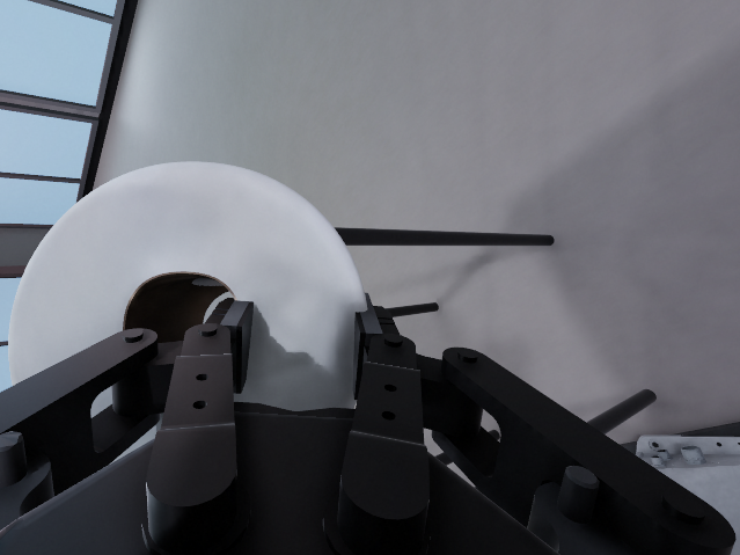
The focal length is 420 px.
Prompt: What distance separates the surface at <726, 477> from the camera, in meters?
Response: 0.649 meters

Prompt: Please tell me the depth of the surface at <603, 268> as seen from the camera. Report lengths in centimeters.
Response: 81.7 centimeters

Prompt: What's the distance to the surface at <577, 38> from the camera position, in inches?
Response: 31.9 inches

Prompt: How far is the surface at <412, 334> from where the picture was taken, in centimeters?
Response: 113.4 centimeters

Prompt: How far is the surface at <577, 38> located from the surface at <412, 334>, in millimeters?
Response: 724 millimeters

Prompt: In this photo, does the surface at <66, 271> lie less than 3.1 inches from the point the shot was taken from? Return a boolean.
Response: false

